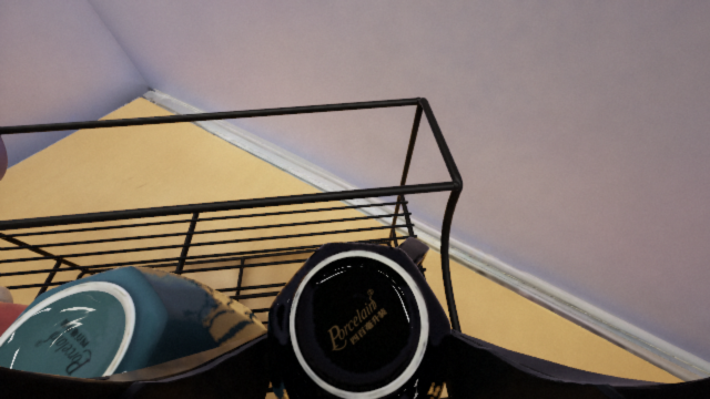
Is the black dish rack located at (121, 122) sitting left or right of the fingertips?
A) right B) left
B) left
I'd like to know the vertical offset, gripper frame, from my fingers' line to the black dish rack.
A) up 3 in B) down 3 in
A) up 3 in
remaining gripper advance to the black dish rack?
A) 4 in B) 7 in C) 13 in D) 22 in
A) 4 in
